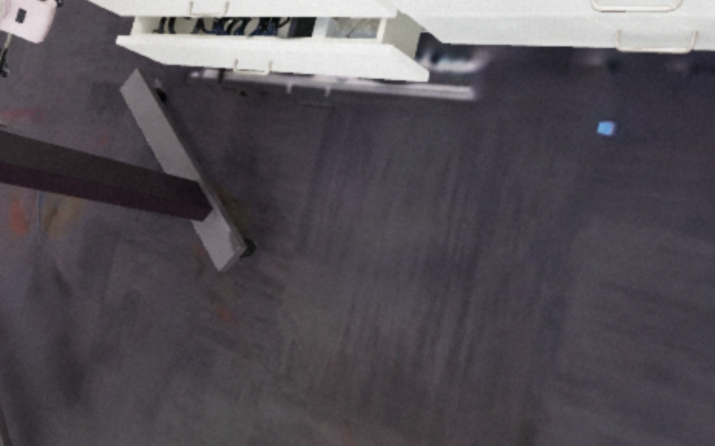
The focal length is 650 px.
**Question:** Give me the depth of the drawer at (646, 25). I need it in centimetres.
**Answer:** roughly 88 cm

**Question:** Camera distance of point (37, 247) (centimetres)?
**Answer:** roughly 199 cm

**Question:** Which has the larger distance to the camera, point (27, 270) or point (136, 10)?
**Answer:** point (27, 270)

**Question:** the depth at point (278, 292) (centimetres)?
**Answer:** roughly 144 cm

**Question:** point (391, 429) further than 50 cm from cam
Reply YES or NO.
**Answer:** YES

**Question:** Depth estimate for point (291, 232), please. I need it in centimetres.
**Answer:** roughly 145 cm

